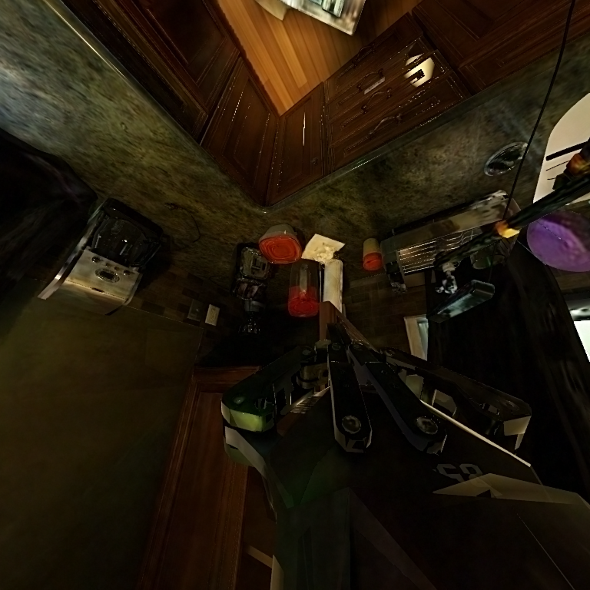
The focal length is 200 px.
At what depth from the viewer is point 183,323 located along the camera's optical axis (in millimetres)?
1068

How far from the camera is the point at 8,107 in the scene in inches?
19.09

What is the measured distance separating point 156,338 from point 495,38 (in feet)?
4.972

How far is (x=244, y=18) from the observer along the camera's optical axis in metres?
0.897

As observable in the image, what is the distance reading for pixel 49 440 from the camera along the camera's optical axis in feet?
2.083

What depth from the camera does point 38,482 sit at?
602mm

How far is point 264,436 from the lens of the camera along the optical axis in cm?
7.5

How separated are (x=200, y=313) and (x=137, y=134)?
82.5 cm

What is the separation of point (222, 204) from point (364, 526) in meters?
0.819

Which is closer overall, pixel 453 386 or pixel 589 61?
pixel 453 386

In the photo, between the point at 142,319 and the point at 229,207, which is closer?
the point at 229,207

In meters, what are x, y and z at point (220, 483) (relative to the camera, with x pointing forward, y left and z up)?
(0.667, 0.250, -0.637)

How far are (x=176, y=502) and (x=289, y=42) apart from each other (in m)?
2.047

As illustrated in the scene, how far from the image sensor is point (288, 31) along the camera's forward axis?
3.031ft

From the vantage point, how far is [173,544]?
26.68 inches

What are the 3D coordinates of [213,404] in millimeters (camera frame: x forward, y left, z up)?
(826, 339, -458)

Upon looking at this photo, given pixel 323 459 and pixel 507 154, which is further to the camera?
pixel 507 154
